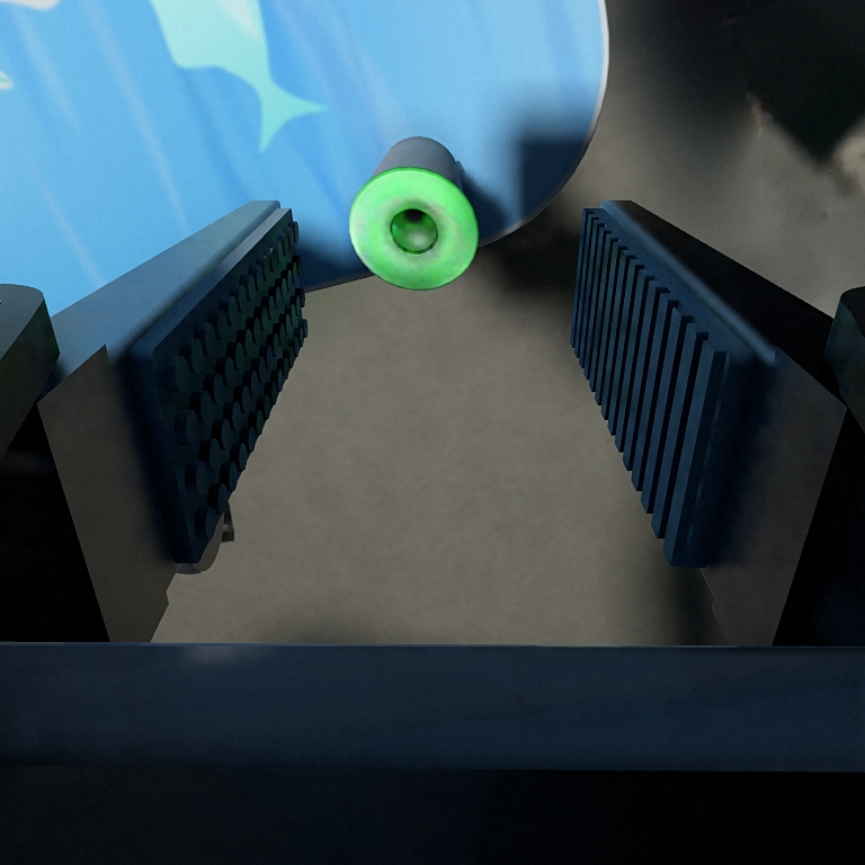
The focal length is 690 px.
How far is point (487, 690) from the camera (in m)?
0.024
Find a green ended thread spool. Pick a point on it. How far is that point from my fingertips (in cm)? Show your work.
Where the fingertips would meet: pixel (439, 277), depth ~ 11.2 cm
Green ended thread spool: pixel (434, 247), depth ~ 11.0 cm
Forward = object depth - fingertip depth = 11.0 - 11.2 = -0.2 cm
Right of the fingertips ~ -0.1 cm
Down from the fingertips ~ -0.4 cm
Total distance = sqrt(forward**2 + right**2 + down**2) = sqrt((-0.2)**2 + (-0.1)**2 + (-0.4)**2) = 0.5 cm
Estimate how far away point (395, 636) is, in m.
0.981
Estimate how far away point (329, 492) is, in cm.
86.8
